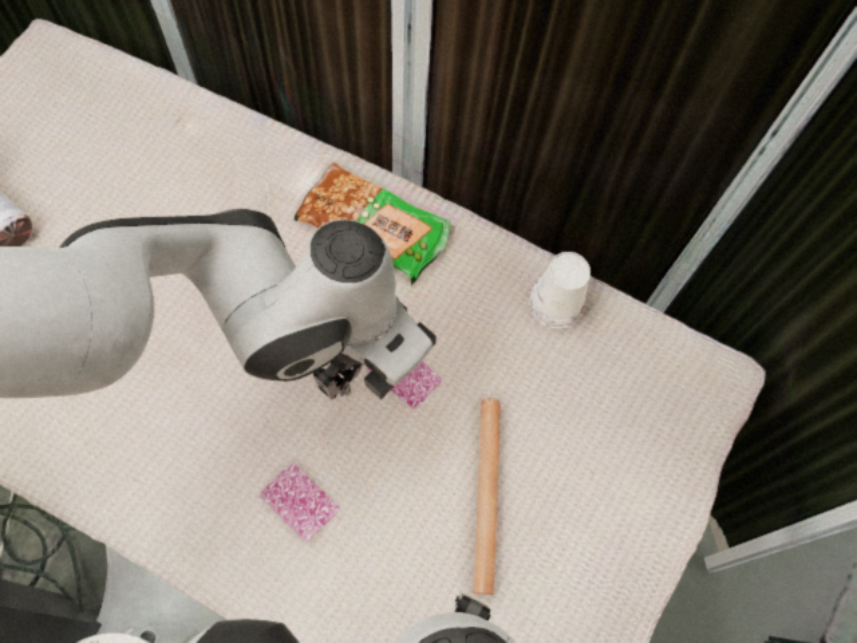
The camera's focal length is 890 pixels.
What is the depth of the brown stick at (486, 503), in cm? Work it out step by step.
Physical size: about 24.1 cm
Edge pixels: (483, 595), (491, 398)
Size in pixels = sqrt((491 - 483)^2 + (595 - 398)^2) = 197 px
Depth = focal length * physical size / size in pixels = 890 * 24.1 / 197 = 108.9 cm
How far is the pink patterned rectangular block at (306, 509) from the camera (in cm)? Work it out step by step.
Physical size: about 8.5 cm
Edge pixels: (275, 478), (323, 526)
Size in pixels = sqrt((323 - 275)^2 + (526 - 478)^2) = 68 px
Depth = focal length * physical size / size in pixels = 890 * 8.5 / 68 = 111.2 cm
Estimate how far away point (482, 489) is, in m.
1.09
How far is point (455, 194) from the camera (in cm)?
146.8
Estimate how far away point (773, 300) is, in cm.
120.6
